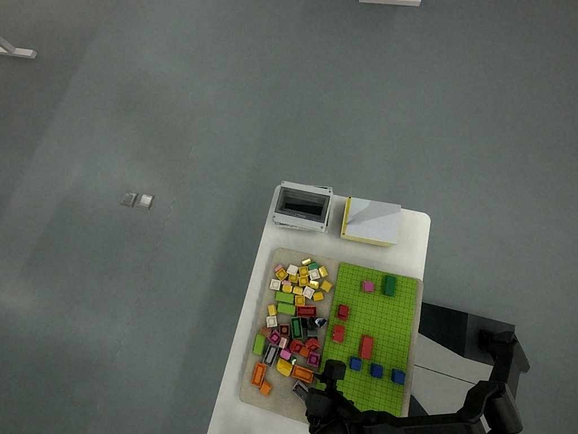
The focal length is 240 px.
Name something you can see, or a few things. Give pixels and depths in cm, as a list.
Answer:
- cardboard box (378, 222): 83.9 cm

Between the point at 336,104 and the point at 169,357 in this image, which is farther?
the point at 336,104

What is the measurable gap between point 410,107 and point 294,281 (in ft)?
5.55

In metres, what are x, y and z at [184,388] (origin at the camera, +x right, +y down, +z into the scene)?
(-0.665, 1.088, 1.551)

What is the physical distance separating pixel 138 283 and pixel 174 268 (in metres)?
0.28

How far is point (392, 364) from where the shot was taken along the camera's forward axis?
0.75m

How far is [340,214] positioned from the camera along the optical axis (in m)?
0.94

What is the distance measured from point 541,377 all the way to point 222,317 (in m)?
1.88

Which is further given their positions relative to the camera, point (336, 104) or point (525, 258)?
point (336, 104)

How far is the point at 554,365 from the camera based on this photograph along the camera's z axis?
4.472 feet

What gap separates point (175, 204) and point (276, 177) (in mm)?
804

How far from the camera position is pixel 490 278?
150.2cm

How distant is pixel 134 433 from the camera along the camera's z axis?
1.52 metres

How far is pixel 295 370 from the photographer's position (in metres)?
0.78

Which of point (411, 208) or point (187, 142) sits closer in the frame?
point (411, 208)

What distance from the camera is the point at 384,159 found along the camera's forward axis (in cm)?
176.1

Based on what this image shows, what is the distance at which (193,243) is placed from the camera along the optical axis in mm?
1775

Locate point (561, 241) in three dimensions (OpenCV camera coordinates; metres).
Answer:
(1.680, 0.148, 1.507)
